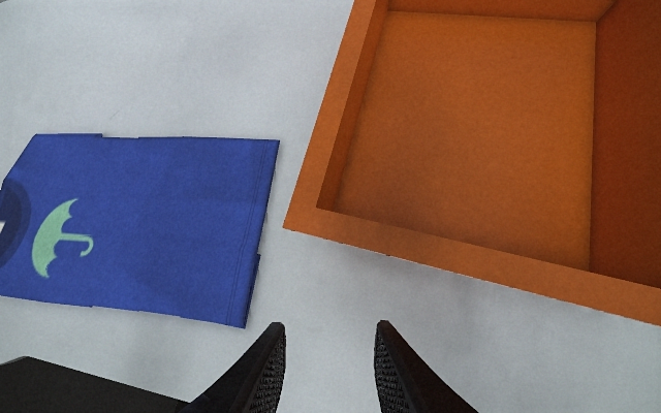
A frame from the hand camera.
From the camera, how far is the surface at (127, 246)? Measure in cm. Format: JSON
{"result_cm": 28.3}
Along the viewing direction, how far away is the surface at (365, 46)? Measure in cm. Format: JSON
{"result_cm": 23.5}
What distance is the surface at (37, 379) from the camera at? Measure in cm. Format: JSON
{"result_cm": 101.2}
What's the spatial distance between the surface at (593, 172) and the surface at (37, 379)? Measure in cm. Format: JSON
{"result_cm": 187.9}
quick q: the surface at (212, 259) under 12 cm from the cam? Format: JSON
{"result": false}
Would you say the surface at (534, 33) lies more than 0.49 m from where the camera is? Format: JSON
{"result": false}
